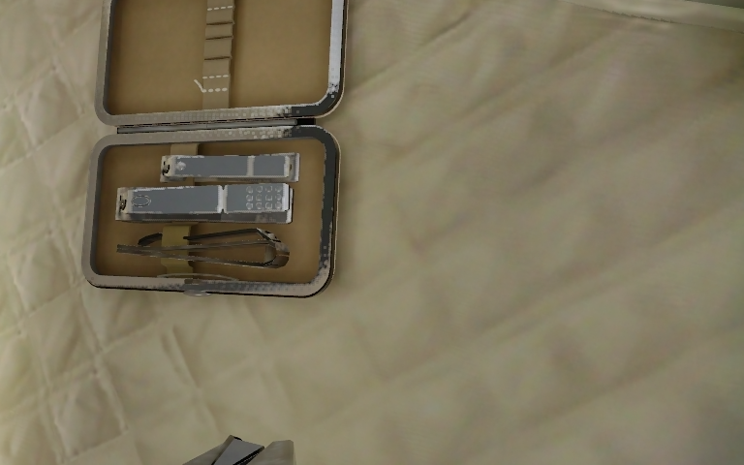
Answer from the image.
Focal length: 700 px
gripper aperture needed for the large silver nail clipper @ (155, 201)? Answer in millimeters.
14 mm
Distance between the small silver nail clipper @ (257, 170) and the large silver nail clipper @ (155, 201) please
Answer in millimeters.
40 mm
